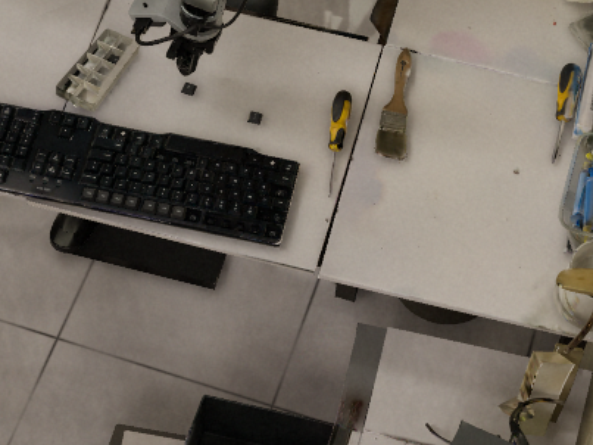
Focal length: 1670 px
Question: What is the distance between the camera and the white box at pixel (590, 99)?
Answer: approximately 230 cm

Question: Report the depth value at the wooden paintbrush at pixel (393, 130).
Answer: approximately 228 cm

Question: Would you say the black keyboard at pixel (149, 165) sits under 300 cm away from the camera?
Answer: yes

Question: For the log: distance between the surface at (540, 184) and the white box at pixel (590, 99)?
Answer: approximately 15 cm

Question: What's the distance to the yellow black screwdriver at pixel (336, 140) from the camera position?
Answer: approximately 225 cm

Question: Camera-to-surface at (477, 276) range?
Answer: approximately 217 cm

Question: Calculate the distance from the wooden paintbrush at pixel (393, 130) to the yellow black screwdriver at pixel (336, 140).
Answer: approximately 9 cm

